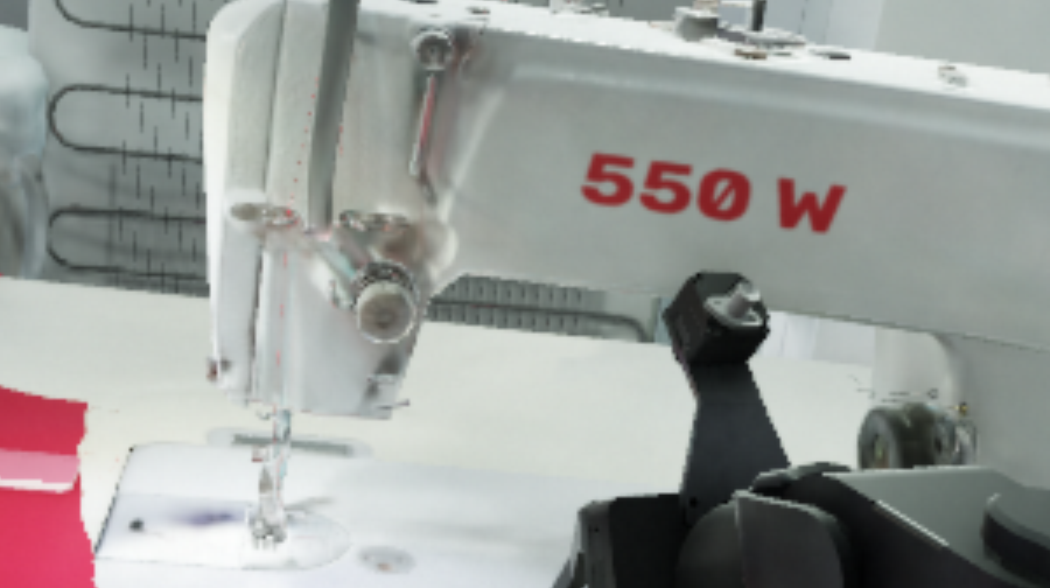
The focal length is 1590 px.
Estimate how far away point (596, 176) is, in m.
0.571
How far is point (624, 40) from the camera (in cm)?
57.2
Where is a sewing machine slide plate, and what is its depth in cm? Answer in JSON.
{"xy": [155, 530], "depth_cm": 63.8}
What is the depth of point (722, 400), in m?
0.536
